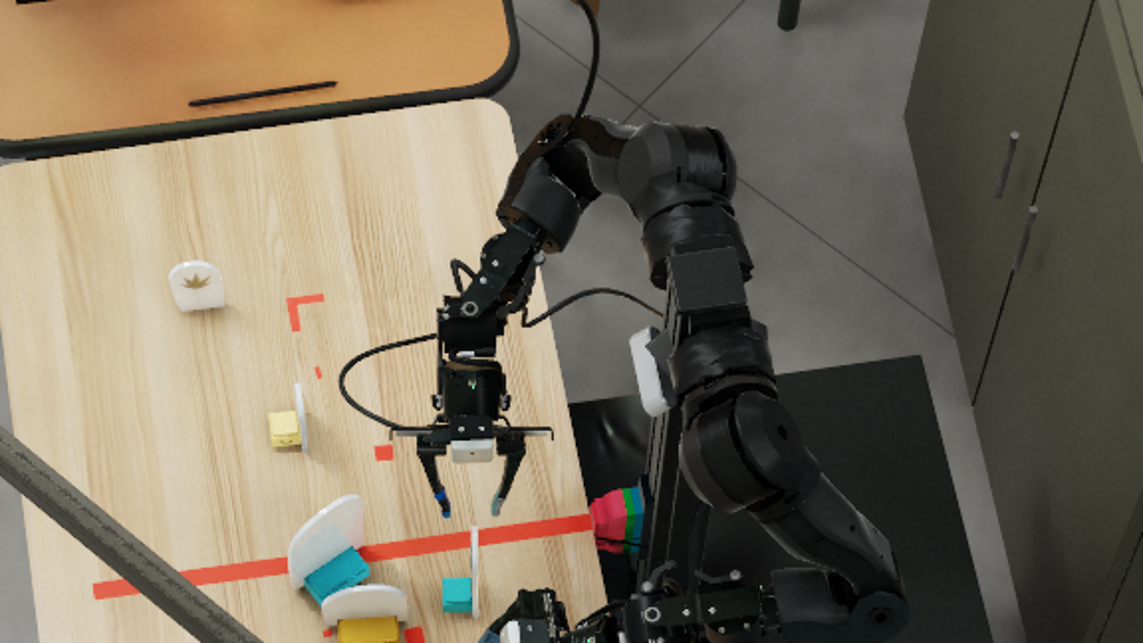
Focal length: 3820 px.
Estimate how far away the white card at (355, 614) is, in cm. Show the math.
True span ≈ 8.9 cm
Opposite edges: (323, 614), (406, 614)
Span in pixels = 406 - 323 = 83 px
Distance from the camera = focal length * true span / span in pixels = 3820 * 8.9 / 83 = 409.6 cm
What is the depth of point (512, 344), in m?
4.220
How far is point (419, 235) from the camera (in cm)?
428.8
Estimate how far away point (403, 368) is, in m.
4.205
